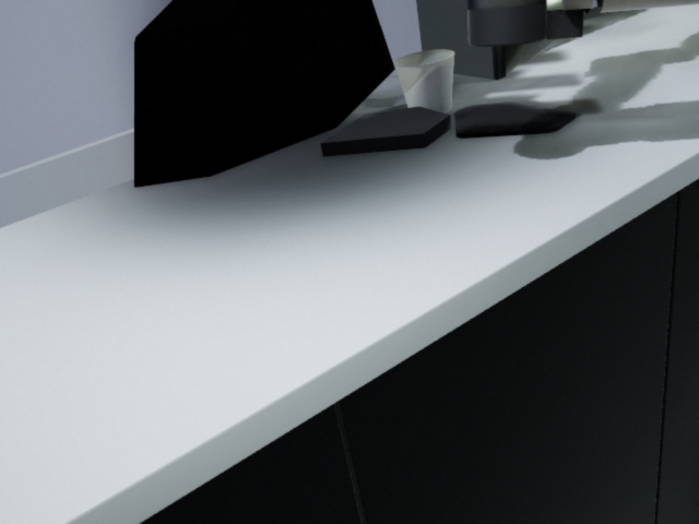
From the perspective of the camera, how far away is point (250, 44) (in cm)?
92.1

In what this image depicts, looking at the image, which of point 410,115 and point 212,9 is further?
point 410,115

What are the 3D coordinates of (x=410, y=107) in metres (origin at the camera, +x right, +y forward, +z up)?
(0.090, 1.023, 0.231)

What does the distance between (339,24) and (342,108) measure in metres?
0.12

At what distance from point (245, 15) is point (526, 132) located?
39.9cm

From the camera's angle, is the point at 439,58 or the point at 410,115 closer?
the point at 410,115

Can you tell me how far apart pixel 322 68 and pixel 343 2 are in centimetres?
9.8

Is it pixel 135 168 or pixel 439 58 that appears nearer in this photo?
pixel 135 168

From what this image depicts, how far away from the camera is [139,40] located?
89.6cm

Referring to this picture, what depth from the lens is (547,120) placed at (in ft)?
2.93

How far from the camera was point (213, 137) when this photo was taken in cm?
93.0

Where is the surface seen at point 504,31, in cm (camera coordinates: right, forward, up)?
(14.9, 65.9, 22.2)

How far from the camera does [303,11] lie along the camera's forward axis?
0.96 m

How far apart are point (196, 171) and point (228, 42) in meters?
0.18

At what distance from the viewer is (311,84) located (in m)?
1.00

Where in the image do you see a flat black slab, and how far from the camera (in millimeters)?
(508,114), 942 millimeters

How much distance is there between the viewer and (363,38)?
3.383 ft

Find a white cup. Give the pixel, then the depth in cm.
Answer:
(425, 82), 98.0 cm

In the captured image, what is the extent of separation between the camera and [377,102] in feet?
3.56
